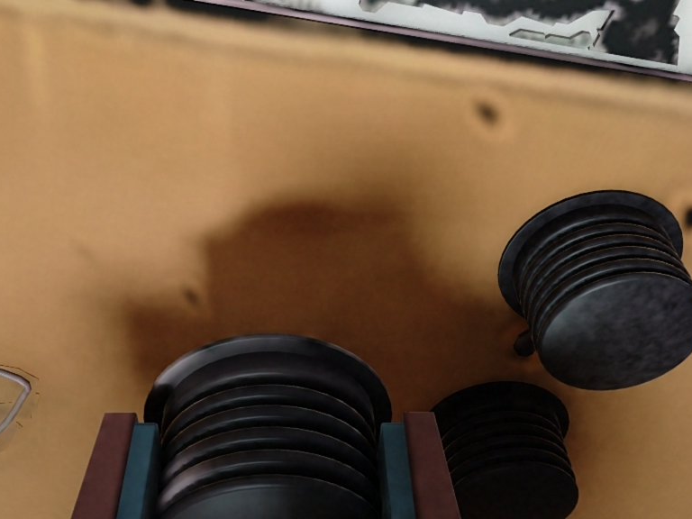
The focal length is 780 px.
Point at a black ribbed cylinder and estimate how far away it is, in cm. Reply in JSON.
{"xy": [611, 281], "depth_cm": 14.2}
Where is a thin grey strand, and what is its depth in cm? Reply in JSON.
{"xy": [13, 413], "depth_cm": 19.5}
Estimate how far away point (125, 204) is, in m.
0.157
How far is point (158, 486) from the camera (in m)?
0.107
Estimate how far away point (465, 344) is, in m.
0.184
